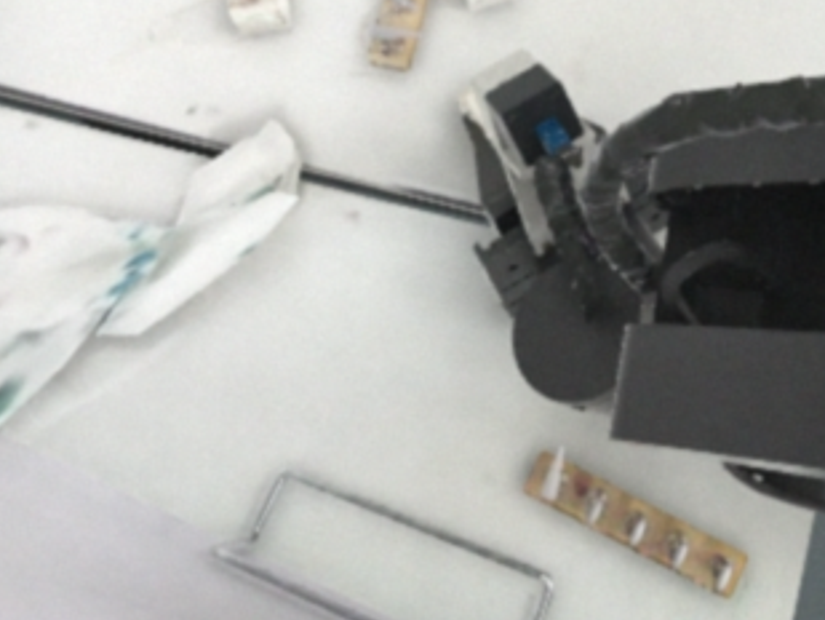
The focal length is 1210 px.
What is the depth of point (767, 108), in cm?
23.4
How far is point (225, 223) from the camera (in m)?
0.616
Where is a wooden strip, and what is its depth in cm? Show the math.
Location: (620, 506)
Opposite edges: (534, 465), (740, 574)
Apparent size = √((740 − 534)² + (574 − 465)²) = 233 px
Actual size ≈ 11.3 cm
Distance from the camera = focal length × actual size / apparent size = 1210 × 11.3 / 233 = 58.7 cm
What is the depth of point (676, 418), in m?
0.285
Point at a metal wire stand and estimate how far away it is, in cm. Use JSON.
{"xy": [289, 586], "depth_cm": 52.4}
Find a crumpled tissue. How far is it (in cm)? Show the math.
Location: (246, 164)
Opposite edges: (190, 181), (301, 152)
Apparent size = √((301 − 190)² + (181 − 152)²) = 115 px
Actual size ≈ 6.0 cm
Distance from the camera = focal length × actual size / apparent size = 1210 × 6.0 / 115 = 63.1 cm
